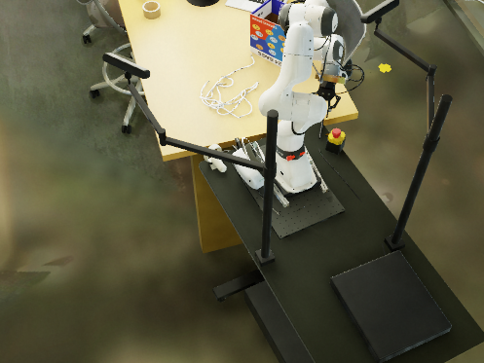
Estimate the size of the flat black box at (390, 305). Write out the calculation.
Physical span: about 35.3 cm
Edges: (365, 263), (415, 346)
Apparent span = sqrt((415 - 365)^2 + (346 - 263)^2) = 97 px
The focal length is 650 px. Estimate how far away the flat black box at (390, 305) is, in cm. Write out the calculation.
Depth = focal length * physical span / apparent span = 650 * 35.3 / 97 = 236.5 cm
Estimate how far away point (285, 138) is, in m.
2.52
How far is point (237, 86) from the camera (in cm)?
309.0
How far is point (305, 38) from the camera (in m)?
2.33
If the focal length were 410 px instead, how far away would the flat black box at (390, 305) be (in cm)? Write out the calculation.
Depth = focal length * physical span / apparent span = 410 * 35.3 / 97 = 149.2 cm
